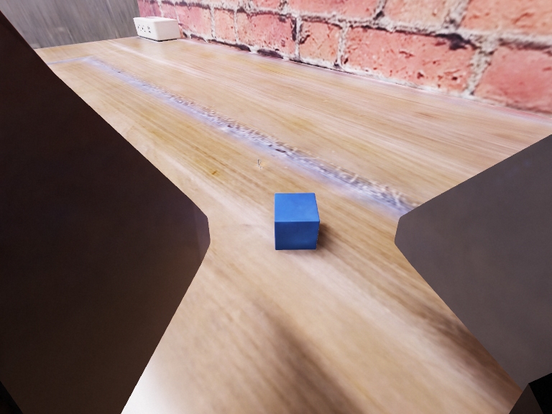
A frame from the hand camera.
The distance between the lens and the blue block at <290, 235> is 0.146 m.
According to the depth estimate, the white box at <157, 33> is 0.692 m from the camera.
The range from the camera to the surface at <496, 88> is 0.317 m.
